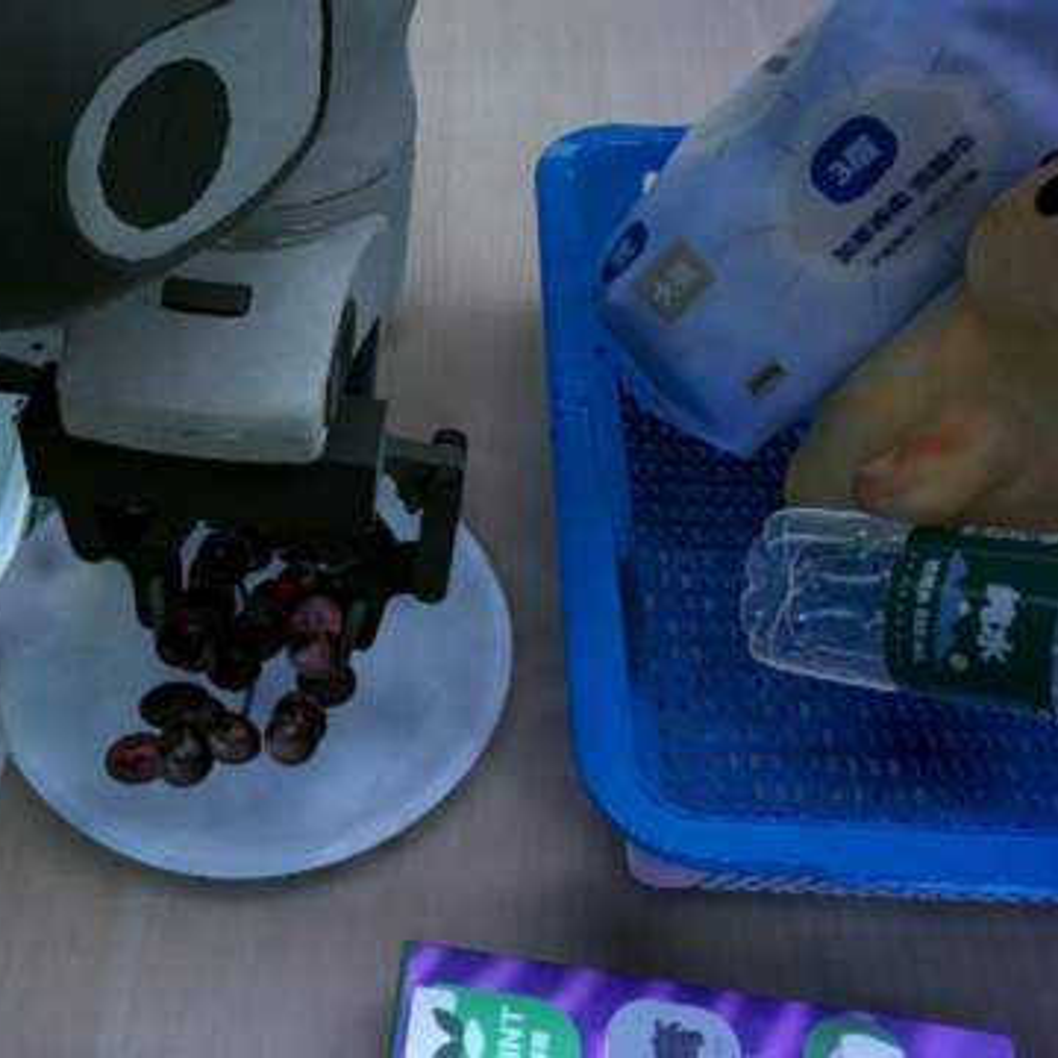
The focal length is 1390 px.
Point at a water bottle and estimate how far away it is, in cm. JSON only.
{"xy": [833, 583], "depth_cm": 50.1}
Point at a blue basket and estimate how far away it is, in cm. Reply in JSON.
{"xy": [609, 712], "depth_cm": 42.0}
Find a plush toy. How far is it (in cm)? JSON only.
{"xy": [971, 389], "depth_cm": 49.3}
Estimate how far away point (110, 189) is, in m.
0.249
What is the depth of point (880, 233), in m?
0.514
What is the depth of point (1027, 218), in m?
0.460
